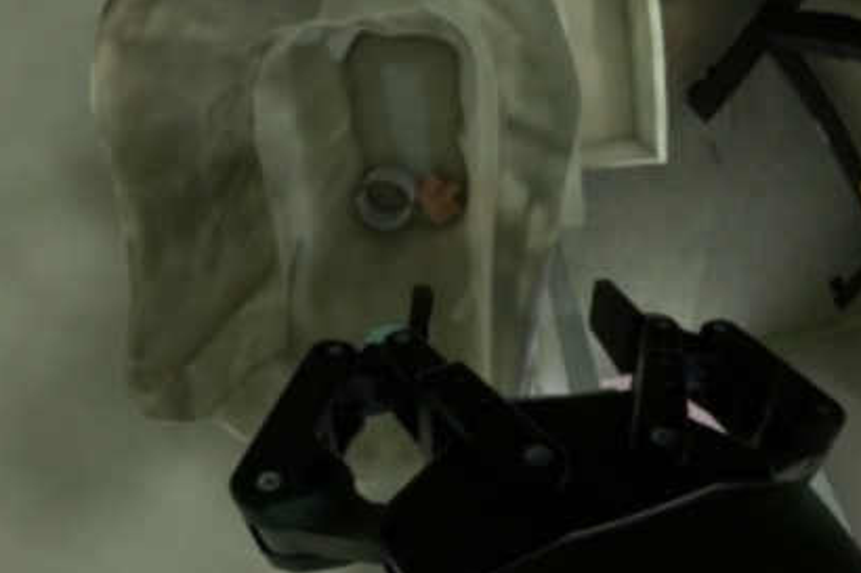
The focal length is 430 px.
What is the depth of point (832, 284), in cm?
116.9
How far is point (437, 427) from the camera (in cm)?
9.5
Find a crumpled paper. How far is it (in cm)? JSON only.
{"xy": [442, 198], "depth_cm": 39.4}
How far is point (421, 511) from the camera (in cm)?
6.4
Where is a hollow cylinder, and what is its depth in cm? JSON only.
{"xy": [376, 217], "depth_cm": 43.4}
